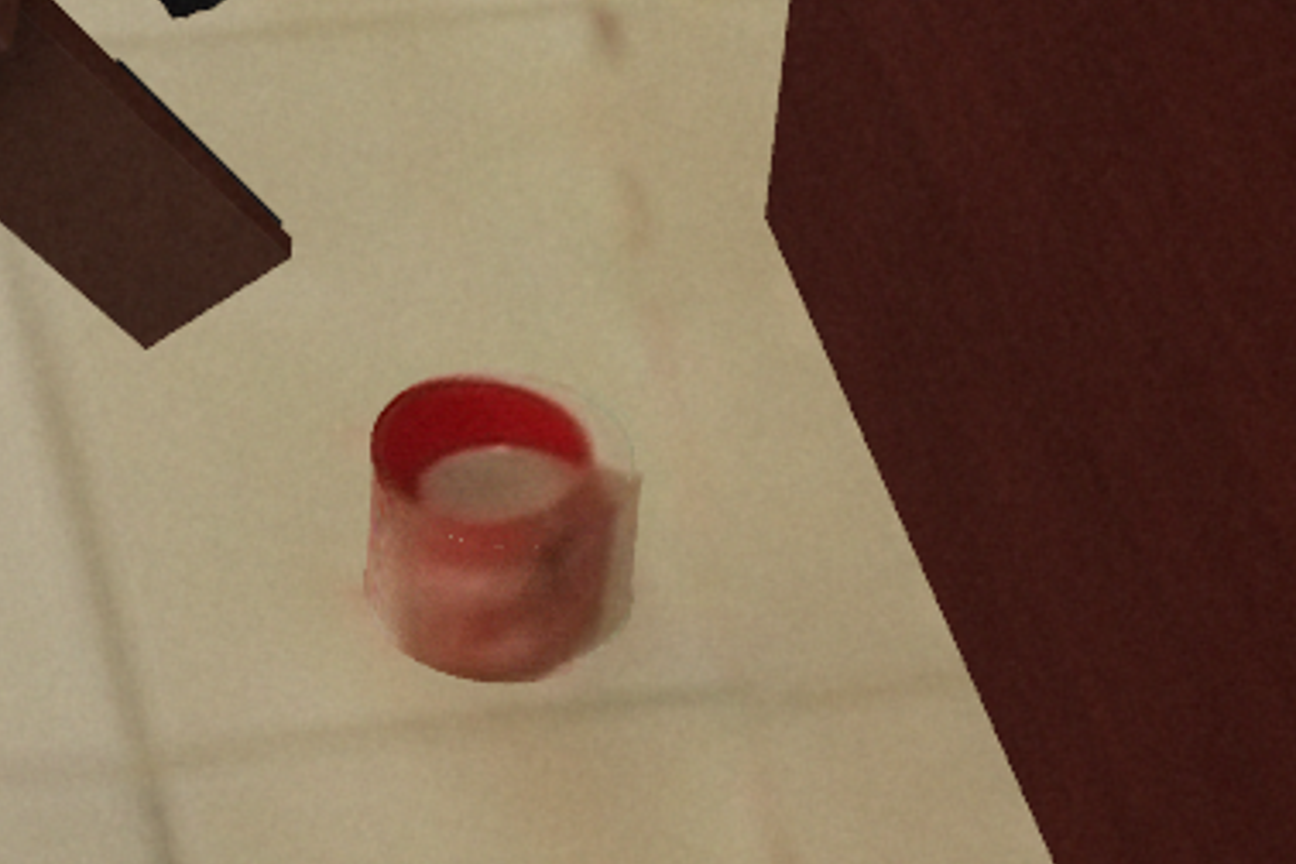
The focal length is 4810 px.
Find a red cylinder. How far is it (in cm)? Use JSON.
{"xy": [550, 481], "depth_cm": 162.3}
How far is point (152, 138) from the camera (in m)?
0.646
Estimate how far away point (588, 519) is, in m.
1.602
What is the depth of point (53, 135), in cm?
64.6
